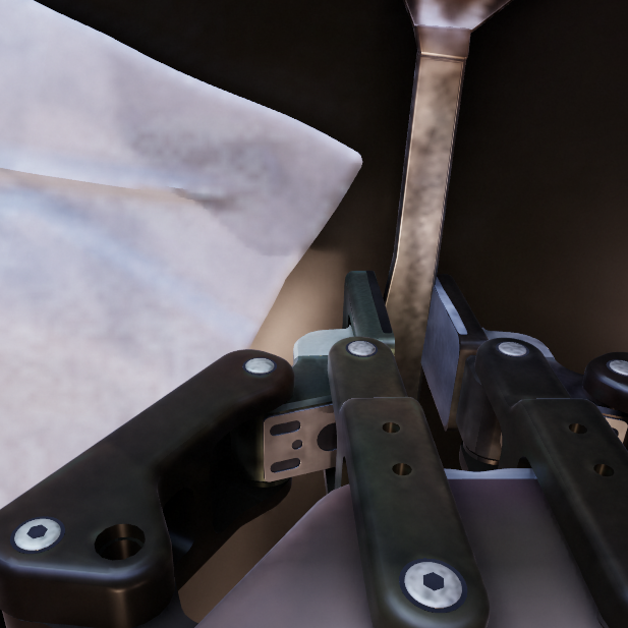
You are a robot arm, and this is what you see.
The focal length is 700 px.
> I'd like the distance from the camera to the spot at pixel <319, 242>.
Approx. 7 inches
> How much distance separates the camera from the spot at pixel <54, 149>?
Approx. 6 inches
> How far into the scene is the spot at pixel <554, 177>, counting from the camera?
Approx. 7 inches
